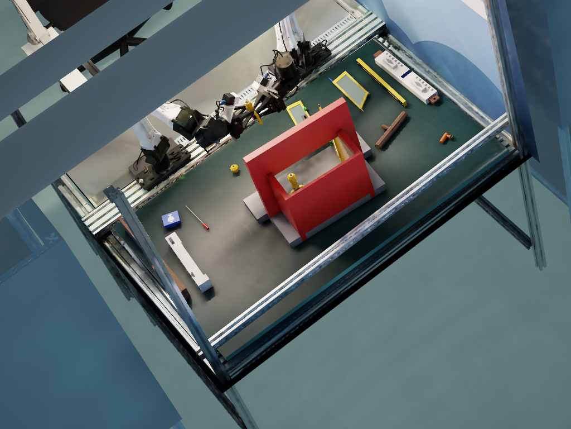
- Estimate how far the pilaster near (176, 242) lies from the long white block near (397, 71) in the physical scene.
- Around 0.95 meters.
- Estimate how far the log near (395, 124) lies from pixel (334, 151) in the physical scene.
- Around 0.22 meters.
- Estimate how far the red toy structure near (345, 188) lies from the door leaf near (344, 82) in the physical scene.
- Around 0.55 meters.
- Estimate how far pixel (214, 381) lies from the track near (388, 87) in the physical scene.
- Around 1.16 meters.
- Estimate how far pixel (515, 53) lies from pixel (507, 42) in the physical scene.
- Around 0.04 meters.
